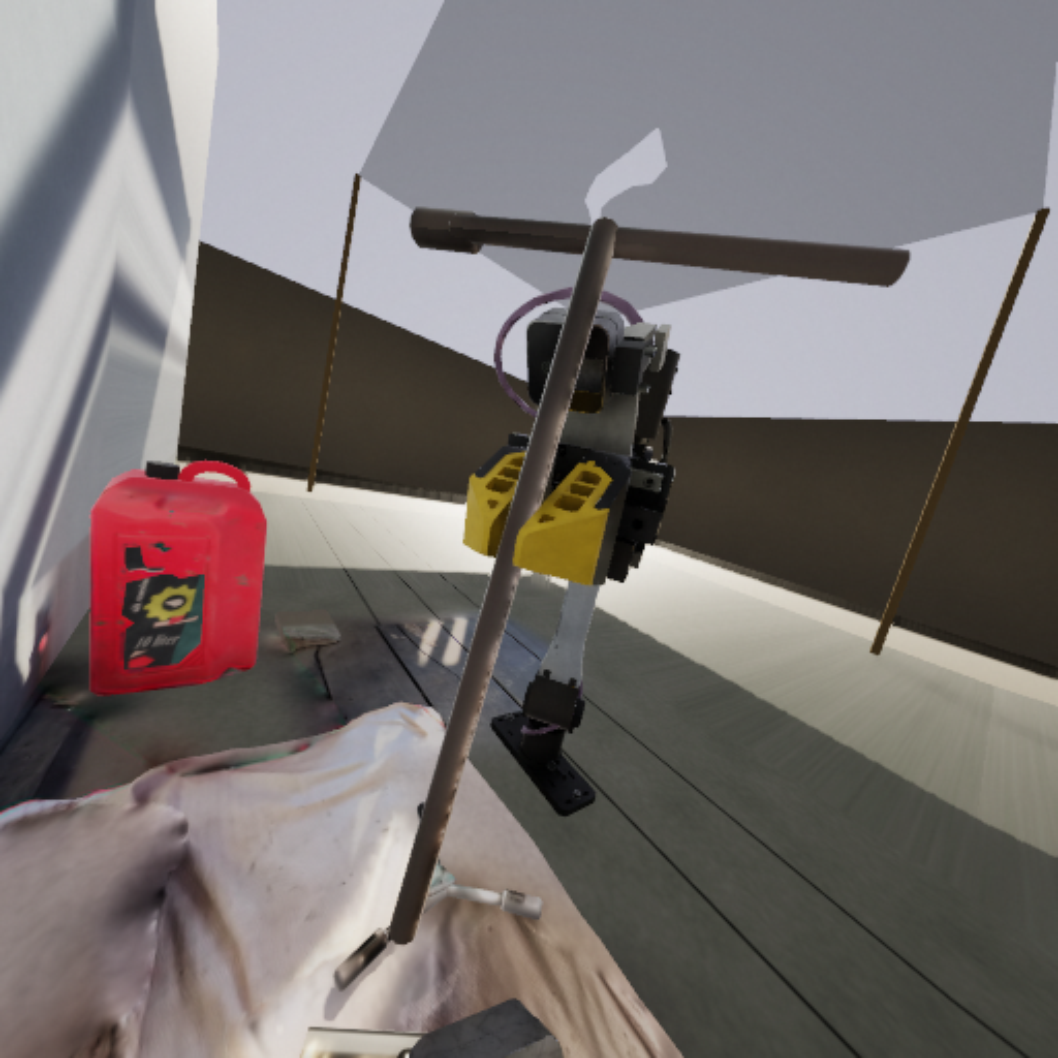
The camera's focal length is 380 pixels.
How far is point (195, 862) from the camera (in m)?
0.368
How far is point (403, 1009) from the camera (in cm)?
30.1
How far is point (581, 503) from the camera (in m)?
0.160
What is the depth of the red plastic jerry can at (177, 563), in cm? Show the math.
Physical size ~ 32.5 cm
Endpoints: (177, 475), (177, 688)
Apparent size = 688 - 475 = 213 px
Distance from the camera = focal length * physical size / apparent size = 380 * 32.5 / 213 = 58.0 cm
